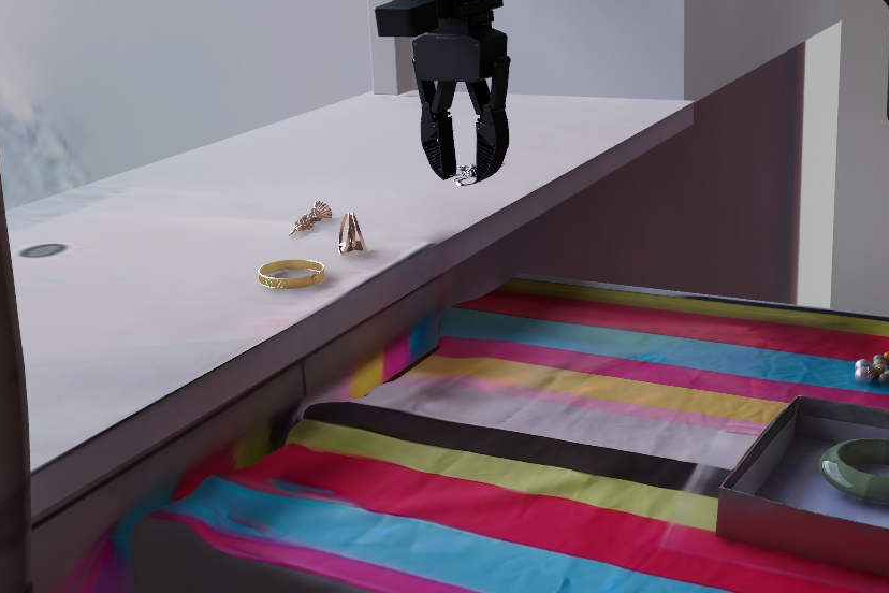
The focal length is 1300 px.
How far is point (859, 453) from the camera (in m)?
0.93
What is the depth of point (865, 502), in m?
0.88
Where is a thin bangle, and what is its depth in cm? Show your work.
Pixel: (265, 268)
Endpoints: (258, 277), (324, 271)
Size in the image = √((324 − 258)² + (277 − 271)²) = 66 px
Physical size ≈ 6.0 cm
Depth = focal length × physical size / size in the image = 1300 × 6.0 / 66 = 118.2 cm
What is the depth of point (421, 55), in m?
1.31
